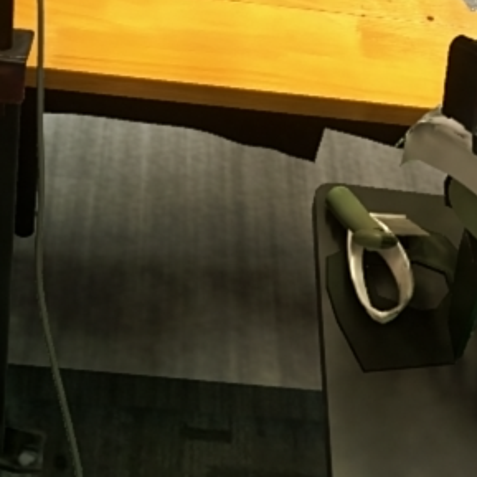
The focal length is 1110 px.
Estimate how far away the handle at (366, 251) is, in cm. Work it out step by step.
Real size ~ 4.6 cm
Endpoints: (348, 258), (399, 241)
Apparent size = sqrt((399 - 348)**2 + (258 - 241)**2) = 54 px
Distance from the camera = focal length * real size / apparent size = 1110 * 4.6 / 54 = 94.6 cm
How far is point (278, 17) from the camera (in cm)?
119.7
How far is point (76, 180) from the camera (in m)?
2.17
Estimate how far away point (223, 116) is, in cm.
227.4
